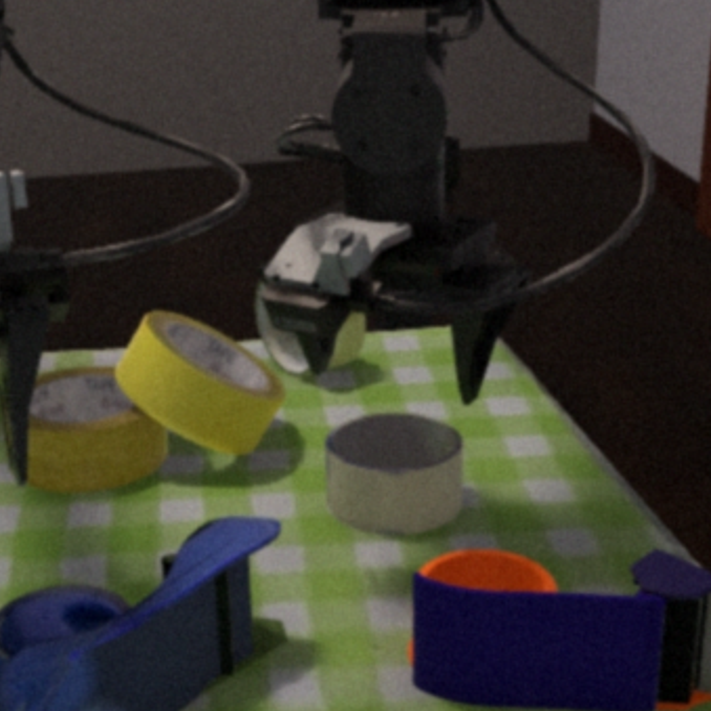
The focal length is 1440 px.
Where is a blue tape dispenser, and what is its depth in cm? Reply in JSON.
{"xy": [135, 670], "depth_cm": 67.7}
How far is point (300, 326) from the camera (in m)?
0.768
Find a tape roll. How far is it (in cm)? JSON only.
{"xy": [422, 491], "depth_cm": 85.4}
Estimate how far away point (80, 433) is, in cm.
91.0
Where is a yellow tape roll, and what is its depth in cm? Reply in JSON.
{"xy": [221, 412], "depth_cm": 91.9}
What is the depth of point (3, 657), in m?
0.681
